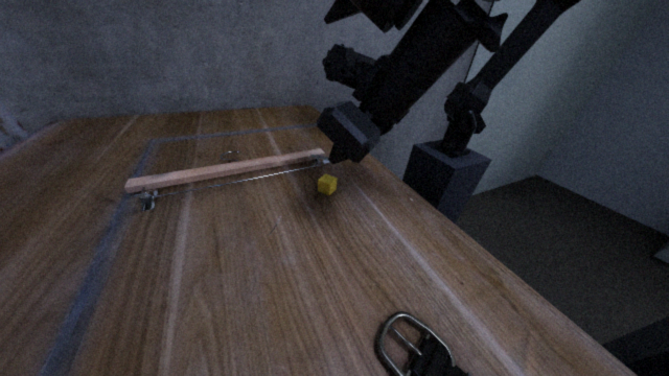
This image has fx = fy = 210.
### How far is pixel column 147, row 63 from me, looking through this camera? Use a full sentence.
The camera is separated from pixel column 147, row 63 by 57.8 centimetres.

### So how far is pixel column 369, row 145 from the dark belt at pixel column 439, row 357? Use a full sentence.
Measured in 3D, the distance from pixel column 369, row 145 to the dark belt at pixel column 439, row 357 is 19.7 centimetres.

### Using depth, how far is pixel column 297, row 97 from the wooden bar at pixel column 165, row 181? Use a full sentence.
A string stretched from pixel column 297, row 97 to the wooden bar at pixel column 165, row 181 would measure 57.3 centimetres.

### Can you tell how far the wooden bar at pixel column 165, row 181 is from the camera? Use a full sentence.
The z-distance from the camera to the wooden bar at pixel column 165, row 181 is 35.4 centimetres.

### is pixel column 297, row 97 more distant from the lens than pixel column 369, row 145
yes

### distance from camera to pixel column 139, row 346? Use a full sentence.
Pixel column 139, row 346 has a depth from the camera of 18.4 centimetres.

### Would the dark belt at pixel column 439, row 357 be more than 8 centimetres from the camera in this shot?
yes

